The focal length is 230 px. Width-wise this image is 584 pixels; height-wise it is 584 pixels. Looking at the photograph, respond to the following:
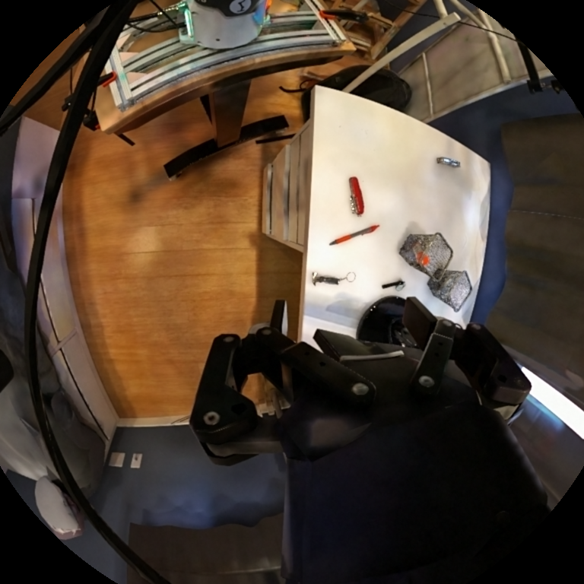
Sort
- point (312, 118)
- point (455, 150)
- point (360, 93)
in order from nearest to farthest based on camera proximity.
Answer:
point (312, 118), point (455, 150), point (360, 93)

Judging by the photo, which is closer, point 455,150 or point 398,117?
point 398,117

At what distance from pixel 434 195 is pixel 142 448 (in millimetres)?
2000

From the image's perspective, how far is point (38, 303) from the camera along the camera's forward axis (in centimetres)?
65.5

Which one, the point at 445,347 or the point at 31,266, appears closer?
the point at 31,266

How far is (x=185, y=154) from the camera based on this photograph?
0.837m

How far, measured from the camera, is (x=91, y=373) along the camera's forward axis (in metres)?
1.069

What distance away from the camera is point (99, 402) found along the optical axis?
1.073m

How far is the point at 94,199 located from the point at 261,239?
0.987m

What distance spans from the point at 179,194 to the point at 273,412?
4.066 feet

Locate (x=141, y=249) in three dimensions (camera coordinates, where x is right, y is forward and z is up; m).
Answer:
(-0.787, 1.041, 0.225)

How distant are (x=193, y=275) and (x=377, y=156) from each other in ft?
3.369

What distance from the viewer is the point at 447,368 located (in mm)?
393

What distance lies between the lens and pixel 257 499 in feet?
2.797

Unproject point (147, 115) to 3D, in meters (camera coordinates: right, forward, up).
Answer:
(-0.306, 0.330, 0.374)

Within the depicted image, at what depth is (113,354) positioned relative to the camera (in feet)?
3.777

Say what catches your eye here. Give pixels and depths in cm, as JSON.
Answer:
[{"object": "desk drawer", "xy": [293, 185], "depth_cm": 65.2}, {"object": "mesh container", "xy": [416, 265], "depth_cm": 53.7}, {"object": "red pocket knife", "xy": [354, 193], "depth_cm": 48.3}]

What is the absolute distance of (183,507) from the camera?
0.755 m
